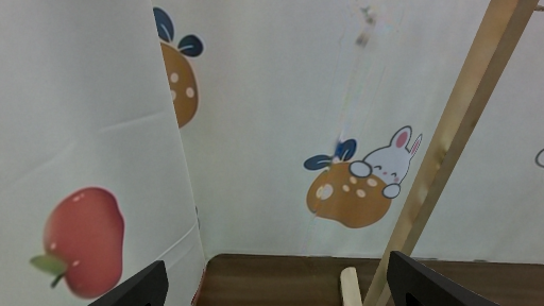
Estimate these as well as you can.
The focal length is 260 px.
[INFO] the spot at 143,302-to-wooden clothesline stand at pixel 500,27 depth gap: 79mm.
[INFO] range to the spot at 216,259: 512mm.
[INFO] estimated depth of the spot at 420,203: 240mm.
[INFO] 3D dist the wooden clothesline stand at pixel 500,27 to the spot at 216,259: 518mm.
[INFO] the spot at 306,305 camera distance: 436mm.
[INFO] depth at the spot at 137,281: 85mm.
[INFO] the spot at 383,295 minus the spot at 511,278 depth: -160mm.
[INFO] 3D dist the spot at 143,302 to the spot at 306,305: 416mm.
